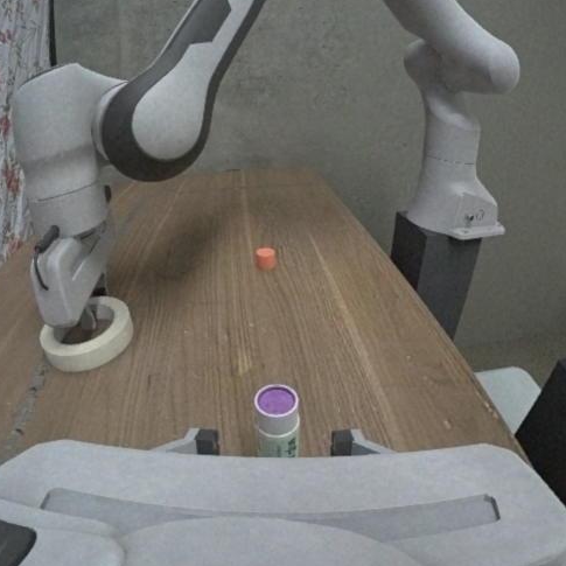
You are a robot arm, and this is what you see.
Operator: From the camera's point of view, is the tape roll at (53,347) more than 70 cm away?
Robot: Nope.
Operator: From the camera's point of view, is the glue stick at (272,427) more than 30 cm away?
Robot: Nope.
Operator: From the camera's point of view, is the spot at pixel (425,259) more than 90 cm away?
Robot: Nope.
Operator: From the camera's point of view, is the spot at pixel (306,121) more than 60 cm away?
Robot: Yep.
